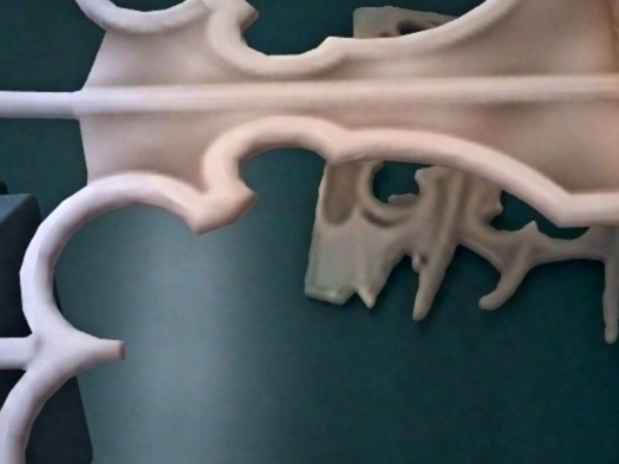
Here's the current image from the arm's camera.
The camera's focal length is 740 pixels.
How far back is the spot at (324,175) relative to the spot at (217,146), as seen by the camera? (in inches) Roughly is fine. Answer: 4
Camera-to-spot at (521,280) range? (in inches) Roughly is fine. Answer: 6
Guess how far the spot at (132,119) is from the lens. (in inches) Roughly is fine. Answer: 2
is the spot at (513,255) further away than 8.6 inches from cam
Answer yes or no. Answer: No
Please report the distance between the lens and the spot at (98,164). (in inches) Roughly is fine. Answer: 2
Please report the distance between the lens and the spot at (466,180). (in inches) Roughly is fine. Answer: 6
